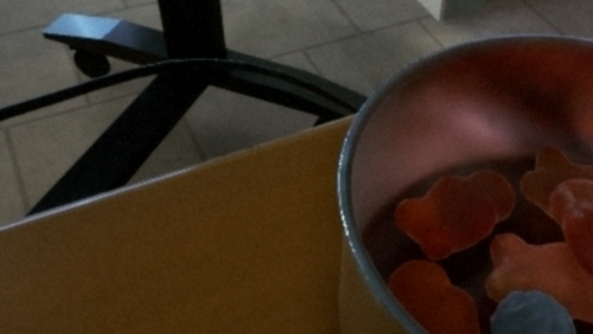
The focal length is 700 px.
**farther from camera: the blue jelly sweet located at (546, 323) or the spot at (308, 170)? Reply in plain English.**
Measured from the camera, the farther of the blue jelly sweet located at (546, 323) and the spot at (308, 170) is the spot at (308, 170).

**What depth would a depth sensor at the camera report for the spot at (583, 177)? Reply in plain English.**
In this image, the depth of the spot at (583, 177) is roughly 4.8 inches.

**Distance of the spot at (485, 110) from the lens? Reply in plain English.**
The spot at (485, 110) is at a depth of 5.1 inches.

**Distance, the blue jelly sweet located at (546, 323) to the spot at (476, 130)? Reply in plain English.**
The segment joining the blue jelly sweet located at (546, 323) and the spot at (476, 130) has a length of 1.8 inches.

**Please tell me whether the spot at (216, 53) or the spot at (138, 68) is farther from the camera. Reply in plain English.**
Measured from the camera, the farther of the spot at (216, 53) and the spot at (138, 68) is the spot at (216, 53).

